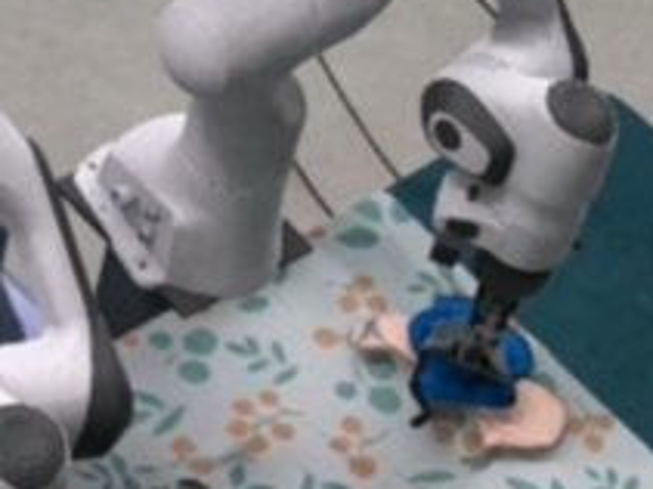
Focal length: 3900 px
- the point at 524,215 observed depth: 3.52m
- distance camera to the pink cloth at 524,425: 3.76m
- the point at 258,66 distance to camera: 3.53m
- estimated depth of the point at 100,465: 3.63m
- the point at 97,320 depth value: 3.03m
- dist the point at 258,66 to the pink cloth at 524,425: 0.48m
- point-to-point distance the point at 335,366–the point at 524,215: 0.34m
